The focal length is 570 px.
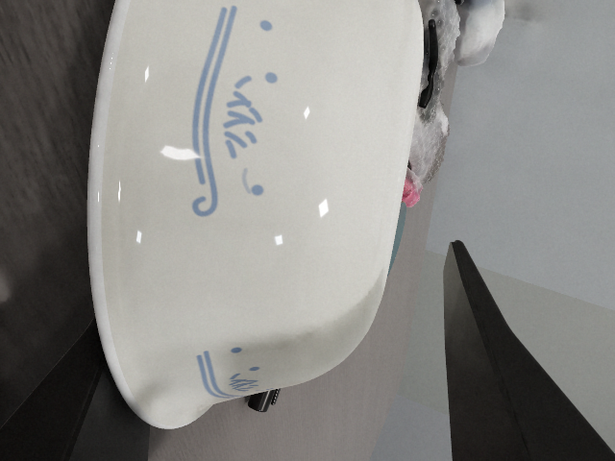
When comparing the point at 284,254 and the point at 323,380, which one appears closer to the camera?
the point at 284,254

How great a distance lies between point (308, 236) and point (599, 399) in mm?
1128

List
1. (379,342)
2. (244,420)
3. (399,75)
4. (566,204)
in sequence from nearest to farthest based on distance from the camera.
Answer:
1. (399,75)
2. (244,420)
3. (379,342)
4. (566,204)

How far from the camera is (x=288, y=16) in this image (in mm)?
103

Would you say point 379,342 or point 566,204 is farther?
point 566,204

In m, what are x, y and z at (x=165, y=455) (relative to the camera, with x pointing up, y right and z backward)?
(-0.089, -0.056, -0.224)

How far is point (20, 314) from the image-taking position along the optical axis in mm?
131

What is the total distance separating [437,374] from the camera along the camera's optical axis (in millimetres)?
1239

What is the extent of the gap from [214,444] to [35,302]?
16.1 centimetres

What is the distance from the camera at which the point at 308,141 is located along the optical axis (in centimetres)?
10.2

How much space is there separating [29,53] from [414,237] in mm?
561

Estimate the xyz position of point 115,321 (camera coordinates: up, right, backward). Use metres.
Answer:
(-0.017, -0.035, -0.104)

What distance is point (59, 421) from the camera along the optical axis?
0.104 m

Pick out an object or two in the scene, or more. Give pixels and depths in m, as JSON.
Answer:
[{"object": "black curved rod", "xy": [427, 92], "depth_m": 0.393}, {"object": "white dish", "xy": [297, 163], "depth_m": 0.102}]

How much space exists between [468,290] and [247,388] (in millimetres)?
57

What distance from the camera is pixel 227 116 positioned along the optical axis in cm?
9.9

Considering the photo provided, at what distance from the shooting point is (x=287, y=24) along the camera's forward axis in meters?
0.103

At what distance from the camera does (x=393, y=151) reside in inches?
4.61
